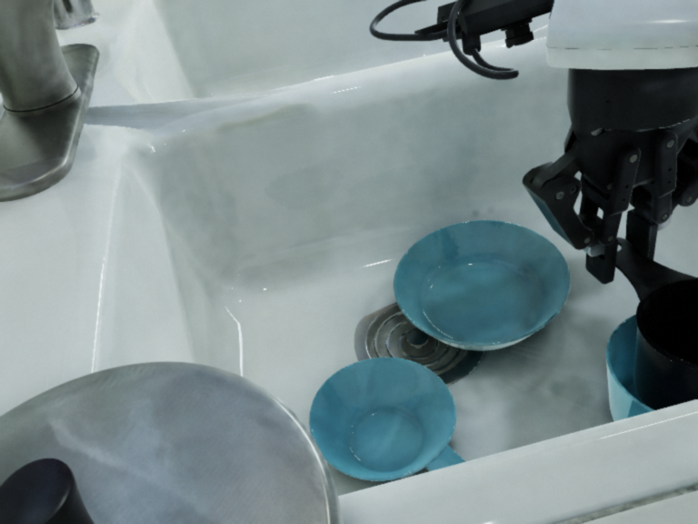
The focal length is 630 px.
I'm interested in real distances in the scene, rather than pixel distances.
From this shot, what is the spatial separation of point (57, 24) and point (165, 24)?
0.173m

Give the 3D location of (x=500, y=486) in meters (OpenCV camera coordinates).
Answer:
(0.051, 0.076, 0.213)

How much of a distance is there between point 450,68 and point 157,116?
0.249m

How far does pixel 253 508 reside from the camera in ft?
0.632

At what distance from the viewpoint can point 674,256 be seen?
512mm

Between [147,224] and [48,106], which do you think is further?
[48,106]

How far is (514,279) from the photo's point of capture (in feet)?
1.822

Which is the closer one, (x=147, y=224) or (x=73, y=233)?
(x=73, y=233)

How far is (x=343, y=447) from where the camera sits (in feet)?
1.456

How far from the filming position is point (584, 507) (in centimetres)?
20.4

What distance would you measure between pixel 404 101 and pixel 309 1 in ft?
1.318

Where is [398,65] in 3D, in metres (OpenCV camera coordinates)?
(0.043, -0.169, 0.545)

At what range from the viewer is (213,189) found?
542mm

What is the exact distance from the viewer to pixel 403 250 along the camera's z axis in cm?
59.8

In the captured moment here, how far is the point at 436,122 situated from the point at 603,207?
0.659 ft

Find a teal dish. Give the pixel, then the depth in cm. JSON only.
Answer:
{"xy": [487, 282], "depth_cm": 55.8}

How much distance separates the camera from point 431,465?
15.63 inches

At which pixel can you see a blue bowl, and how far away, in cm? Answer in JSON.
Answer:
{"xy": [356, 432], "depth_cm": 46.0}

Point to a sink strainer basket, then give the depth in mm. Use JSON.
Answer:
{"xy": [417, 336], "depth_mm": 527}

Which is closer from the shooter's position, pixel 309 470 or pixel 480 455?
pixel 309 470
